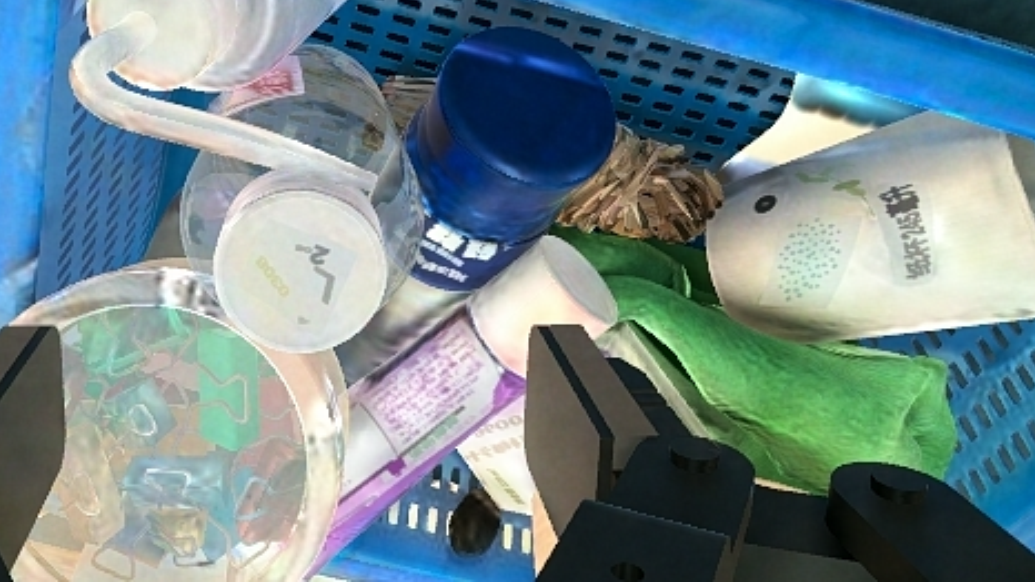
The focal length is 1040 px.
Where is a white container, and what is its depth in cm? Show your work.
Position in the image: (918, 243)
Edge pixels: (877, 129), (900, 332)
Size in the image = √((900 − 877)² + (332 − 129)²) = 204 px
Actual size ≈ 6.3 cm
Depth = focal length × actual size ÷ size in the image = 1040 × 6.3 ÷ 204 = 32.1 cm
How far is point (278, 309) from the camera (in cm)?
19.6
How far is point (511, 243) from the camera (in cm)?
28.2
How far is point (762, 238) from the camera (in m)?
0.325
